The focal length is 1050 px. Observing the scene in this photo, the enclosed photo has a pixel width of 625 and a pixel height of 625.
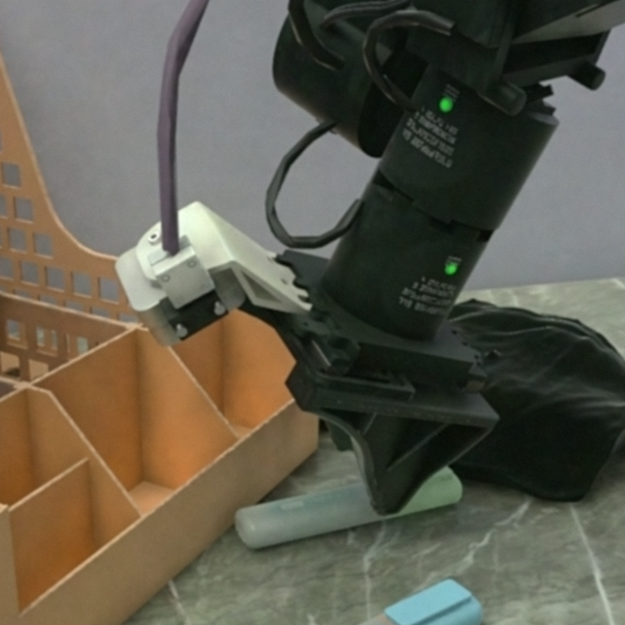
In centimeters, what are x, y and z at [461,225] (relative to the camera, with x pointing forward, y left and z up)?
(42.3, -5.9, 3.5)

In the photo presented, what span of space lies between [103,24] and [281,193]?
0.17 m

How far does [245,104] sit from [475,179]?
36.8 centimetres

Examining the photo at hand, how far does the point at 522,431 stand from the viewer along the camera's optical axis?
0.58m

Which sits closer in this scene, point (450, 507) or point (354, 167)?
point (450, 507)

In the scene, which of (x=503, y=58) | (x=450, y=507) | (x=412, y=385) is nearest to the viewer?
(x=503, y=58)

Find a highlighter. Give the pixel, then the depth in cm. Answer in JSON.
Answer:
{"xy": [315, 514], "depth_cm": 50.6}

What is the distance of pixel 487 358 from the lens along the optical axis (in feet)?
2.13

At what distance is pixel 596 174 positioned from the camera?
0.85 metres

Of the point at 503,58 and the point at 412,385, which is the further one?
the point at 412,385

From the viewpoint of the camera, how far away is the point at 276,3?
0.73 metres

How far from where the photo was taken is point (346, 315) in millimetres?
438

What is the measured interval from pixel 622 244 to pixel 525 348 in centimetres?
26.3

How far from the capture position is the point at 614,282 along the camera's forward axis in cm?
87.8

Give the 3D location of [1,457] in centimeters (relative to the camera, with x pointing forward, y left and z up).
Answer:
(44.8, 13.4, -6.2)

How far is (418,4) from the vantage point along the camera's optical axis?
1.236ft

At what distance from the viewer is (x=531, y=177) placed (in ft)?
2.74

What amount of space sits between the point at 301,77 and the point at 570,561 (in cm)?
25.7
